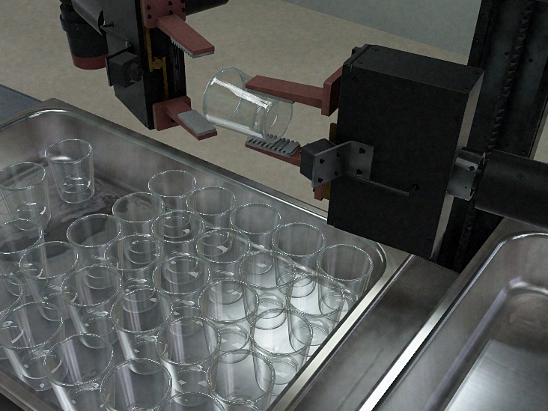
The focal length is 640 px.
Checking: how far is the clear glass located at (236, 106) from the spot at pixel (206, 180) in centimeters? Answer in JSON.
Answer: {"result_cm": 20.9}
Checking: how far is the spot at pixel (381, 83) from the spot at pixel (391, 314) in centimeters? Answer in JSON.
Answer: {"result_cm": 27.1}
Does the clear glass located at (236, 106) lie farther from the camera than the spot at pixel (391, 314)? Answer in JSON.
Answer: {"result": false}
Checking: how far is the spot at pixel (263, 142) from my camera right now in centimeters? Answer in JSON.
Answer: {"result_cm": 52.6}
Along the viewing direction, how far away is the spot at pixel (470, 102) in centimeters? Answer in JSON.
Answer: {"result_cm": 42.1}
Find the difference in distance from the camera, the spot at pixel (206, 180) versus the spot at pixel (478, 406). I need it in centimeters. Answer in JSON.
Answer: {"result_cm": 17.7}
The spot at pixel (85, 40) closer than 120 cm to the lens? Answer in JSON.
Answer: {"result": true}
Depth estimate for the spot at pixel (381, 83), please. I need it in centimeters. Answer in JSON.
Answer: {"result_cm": 42.9}
